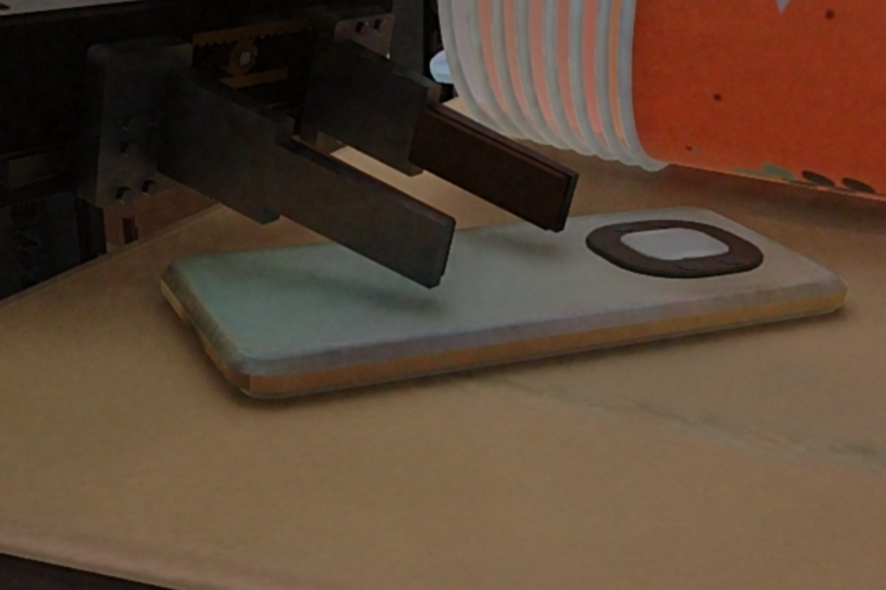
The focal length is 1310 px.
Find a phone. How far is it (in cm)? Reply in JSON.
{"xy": [384, 316], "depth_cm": 29.1}
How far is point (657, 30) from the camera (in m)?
0.383
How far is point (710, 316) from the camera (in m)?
0.315
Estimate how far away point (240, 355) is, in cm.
26.7
